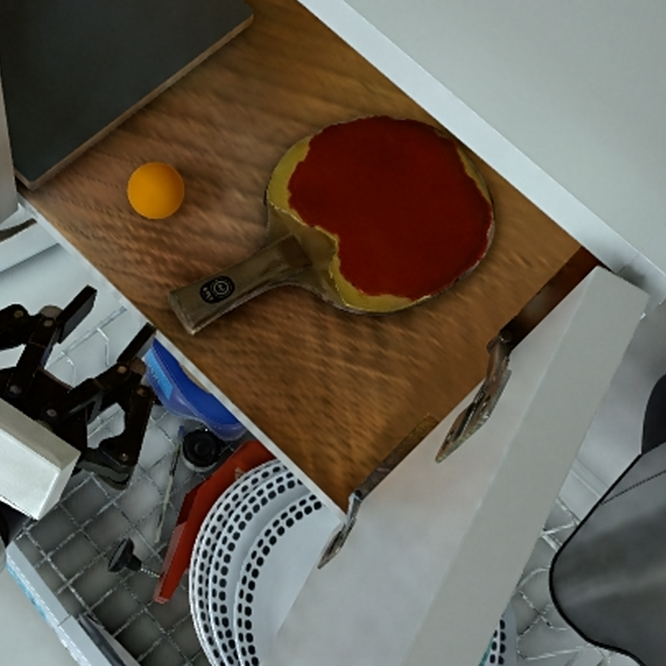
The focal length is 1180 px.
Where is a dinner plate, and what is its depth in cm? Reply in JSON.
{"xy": [250, 485], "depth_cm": 118.1}
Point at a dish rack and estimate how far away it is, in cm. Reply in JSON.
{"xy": [63, 619], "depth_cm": 107.6}
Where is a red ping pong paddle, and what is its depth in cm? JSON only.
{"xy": [403, 226], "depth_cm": 84.9}
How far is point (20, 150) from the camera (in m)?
0.843
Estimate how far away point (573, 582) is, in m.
0.869
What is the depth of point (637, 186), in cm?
38.0
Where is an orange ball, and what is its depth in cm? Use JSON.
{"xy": [158, 193], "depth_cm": 81.4}
